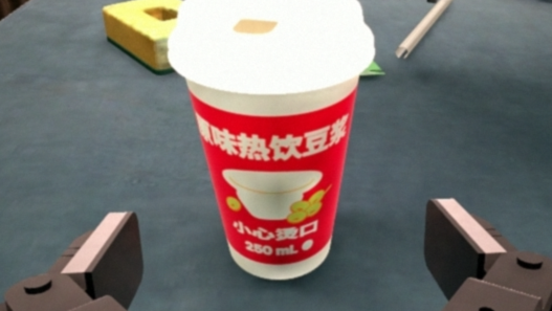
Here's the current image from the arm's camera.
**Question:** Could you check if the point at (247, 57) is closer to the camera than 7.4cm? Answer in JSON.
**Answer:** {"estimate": false}

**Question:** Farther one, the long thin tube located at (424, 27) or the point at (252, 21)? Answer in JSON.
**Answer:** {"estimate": "long thin tube located at (424, 27)"}

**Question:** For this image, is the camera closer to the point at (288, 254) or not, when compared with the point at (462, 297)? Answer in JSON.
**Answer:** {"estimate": false}

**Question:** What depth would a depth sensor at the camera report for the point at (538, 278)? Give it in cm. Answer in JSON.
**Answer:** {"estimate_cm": 9.5}

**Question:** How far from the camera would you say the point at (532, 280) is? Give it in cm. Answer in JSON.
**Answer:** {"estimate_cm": 9.4}

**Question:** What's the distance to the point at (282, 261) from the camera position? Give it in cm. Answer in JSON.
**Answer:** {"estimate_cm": 22.4}

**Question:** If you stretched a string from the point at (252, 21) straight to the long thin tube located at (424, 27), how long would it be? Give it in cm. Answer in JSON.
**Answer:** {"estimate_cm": 30.8}

